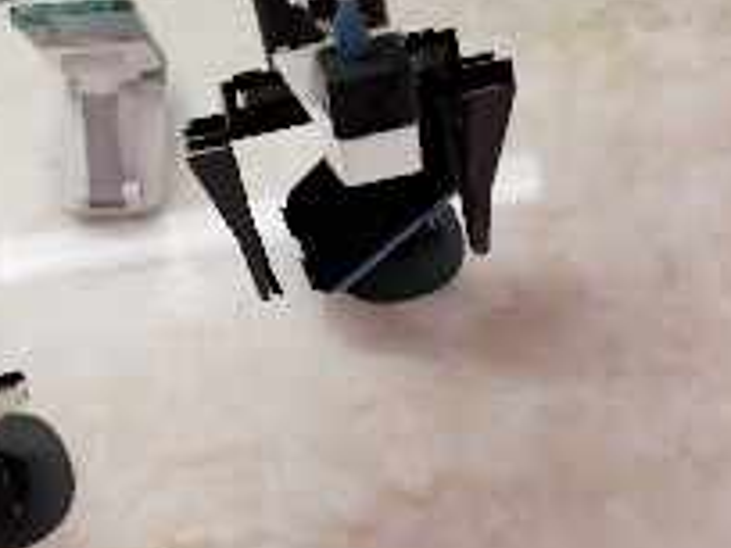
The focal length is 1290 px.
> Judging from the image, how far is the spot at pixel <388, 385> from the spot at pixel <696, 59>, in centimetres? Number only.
28.5
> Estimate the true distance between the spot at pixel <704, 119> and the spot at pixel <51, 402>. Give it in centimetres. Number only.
42.6
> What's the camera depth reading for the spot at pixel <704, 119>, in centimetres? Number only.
83.5
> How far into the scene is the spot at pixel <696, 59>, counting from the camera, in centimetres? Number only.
85.4
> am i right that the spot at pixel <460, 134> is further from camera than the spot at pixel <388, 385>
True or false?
false
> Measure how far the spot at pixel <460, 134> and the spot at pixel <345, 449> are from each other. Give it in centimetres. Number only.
21.3
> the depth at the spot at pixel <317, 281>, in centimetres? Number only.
75.7
